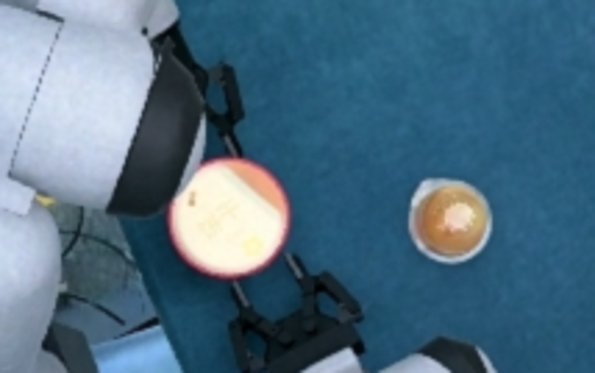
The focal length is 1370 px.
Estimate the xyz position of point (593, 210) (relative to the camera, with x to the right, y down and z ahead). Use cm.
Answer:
(32.3, 2.6, 148.1)

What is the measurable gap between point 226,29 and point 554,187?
0.40 metres

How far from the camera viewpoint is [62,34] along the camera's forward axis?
2.813 ft

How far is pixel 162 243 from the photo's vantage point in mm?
1456

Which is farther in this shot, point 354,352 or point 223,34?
point 223,34

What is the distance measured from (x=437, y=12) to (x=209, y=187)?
0.34 m

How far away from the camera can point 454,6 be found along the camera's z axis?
1.51m

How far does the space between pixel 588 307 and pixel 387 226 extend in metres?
0.23

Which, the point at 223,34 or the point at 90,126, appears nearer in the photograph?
the point at 90,126

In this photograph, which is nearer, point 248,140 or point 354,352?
point 354,352

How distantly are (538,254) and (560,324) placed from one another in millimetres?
78

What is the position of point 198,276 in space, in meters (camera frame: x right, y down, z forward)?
(-0.104, 0.095, 1.452)

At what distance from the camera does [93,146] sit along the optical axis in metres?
0.84

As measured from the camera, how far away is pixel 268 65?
1.49 meters

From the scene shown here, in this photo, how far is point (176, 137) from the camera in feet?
2.81

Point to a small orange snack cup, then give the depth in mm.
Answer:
(451,226), 1417 mm

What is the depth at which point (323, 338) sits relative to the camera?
1.27m

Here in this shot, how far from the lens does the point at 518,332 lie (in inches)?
57.41
